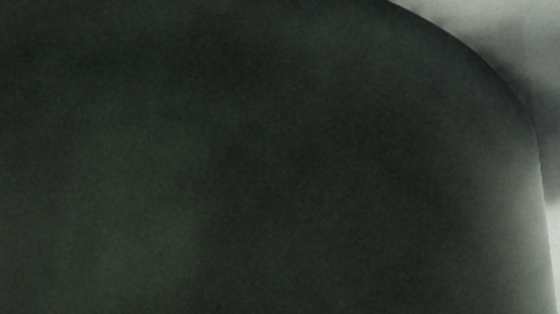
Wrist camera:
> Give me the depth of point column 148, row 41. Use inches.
4.9
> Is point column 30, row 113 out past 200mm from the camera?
no
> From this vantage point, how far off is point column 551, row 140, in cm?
17.2
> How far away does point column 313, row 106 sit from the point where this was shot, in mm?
127
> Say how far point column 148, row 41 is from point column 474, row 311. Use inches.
1.8
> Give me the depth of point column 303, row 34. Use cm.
13.0
